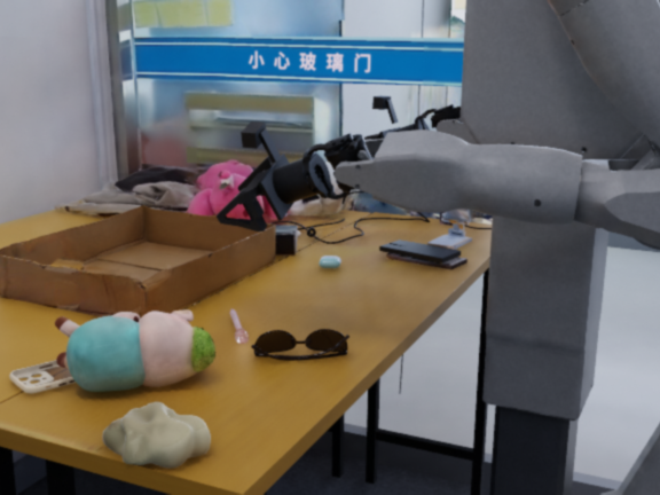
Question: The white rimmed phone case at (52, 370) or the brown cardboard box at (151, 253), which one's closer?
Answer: The white rimmed phone case

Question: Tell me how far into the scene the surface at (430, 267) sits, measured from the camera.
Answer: 1.76 metres

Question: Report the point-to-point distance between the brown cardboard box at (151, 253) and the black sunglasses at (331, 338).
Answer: 0.68 metres

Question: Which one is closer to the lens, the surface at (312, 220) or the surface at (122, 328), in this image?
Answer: The surface at (122, 328)

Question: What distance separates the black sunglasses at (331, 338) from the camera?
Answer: 1.27 metres

